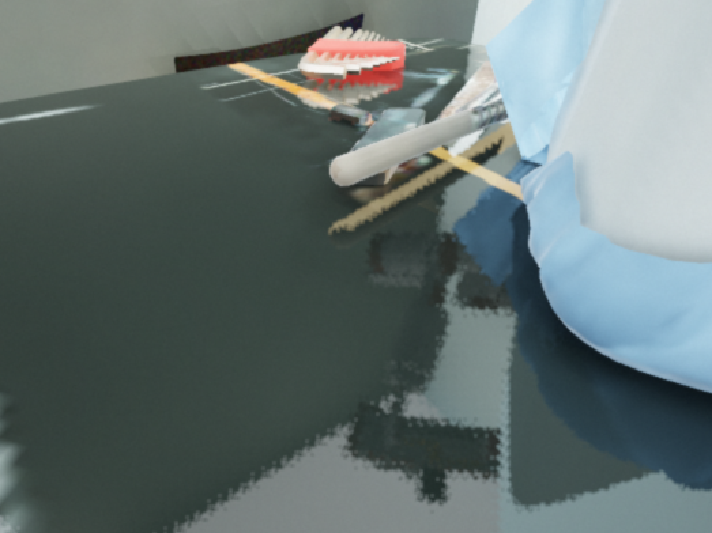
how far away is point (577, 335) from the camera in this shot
16.8 cm

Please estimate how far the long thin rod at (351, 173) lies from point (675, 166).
12.4 cm

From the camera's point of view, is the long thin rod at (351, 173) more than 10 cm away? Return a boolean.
True

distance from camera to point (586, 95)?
22.0 cm

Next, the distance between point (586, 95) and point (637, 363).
12.4 cm

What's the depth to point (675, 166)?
13.7 cm

